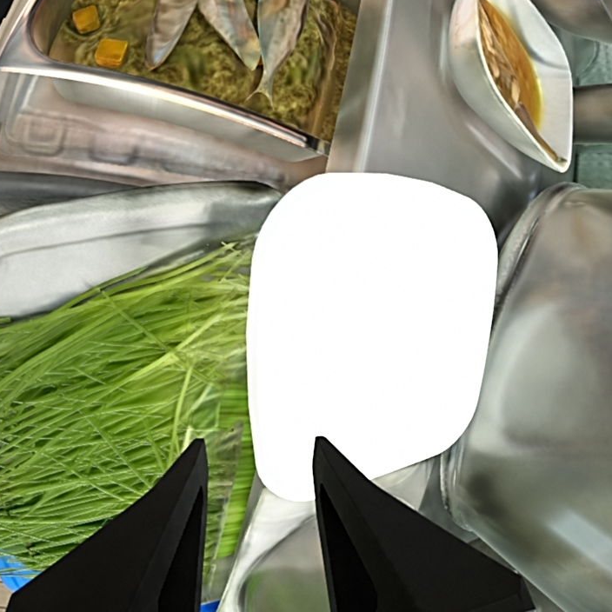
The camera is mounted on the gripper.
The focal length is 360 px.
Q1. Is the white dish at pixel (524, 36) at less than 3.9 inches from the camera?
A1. No

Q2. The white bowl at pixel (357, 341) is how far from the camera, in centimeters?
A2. Approximately 21.0 centimeters

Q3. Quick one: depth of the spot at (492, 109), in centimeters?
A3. Approximately 19.7 centimeters

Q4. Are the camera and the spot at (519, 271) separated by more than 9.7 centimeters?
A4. Yes

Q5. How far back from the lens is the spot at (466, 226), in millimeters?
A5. Approximately 185 millimeters

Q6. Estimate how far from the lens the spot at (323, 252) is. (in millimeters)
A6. Approximately 187 millimeters

